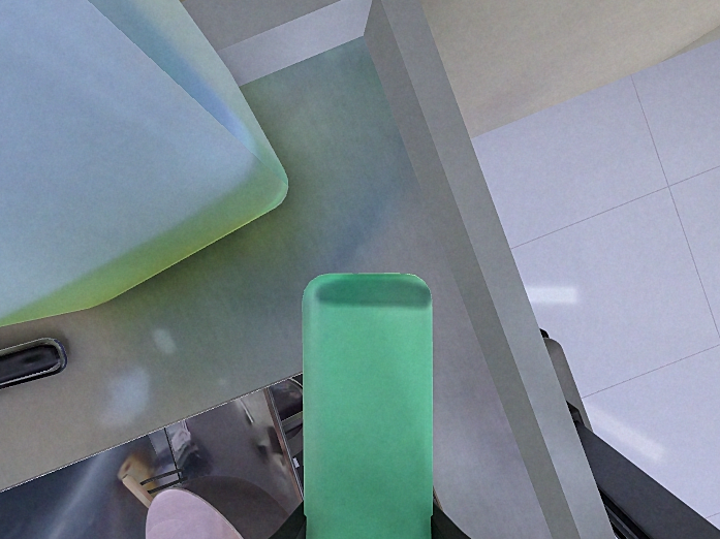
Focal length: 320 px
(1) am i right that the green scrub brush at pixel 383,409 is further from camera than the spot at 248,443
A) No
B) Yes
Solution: A) No
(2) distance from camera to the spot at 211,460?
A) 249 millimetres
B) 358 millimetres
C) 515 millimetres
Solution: C) 515 millimetres
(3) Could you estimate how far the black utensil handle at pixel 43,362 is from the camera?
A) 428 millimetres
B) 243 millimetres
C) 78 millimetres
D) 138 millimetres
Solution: B) 243 millimetres
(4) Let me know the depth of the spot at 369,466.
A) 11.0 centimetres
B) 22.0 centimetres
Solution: A) 11.0 centimetres
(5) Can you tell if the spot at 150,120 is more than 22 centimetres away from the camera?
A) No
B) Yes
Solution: A) No
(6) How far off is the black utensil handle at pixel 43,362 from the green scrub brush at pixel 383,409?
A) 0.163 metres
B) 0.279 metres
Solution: B) 0.279 metres
